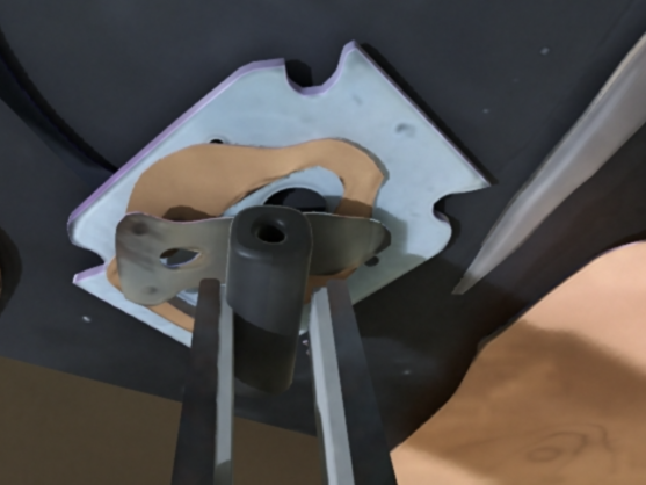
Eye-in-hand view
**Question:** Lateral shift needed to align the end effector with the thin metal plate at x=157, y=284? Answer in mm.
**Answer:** Left: 28mm

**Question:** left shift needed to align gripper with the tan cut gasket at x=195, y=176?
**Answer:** Yes

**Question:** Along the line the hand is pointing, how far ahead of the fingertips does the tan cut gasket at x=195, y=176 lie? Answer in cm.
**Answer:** 2.2cm

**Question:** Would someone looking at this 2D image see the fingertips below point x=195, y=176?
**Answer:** Yes

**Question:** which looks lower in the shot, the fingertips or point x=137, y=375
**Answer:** Point x=137, y=375

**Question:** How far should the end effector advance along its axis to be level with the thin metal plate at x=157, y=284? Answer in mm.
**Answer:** 13mm

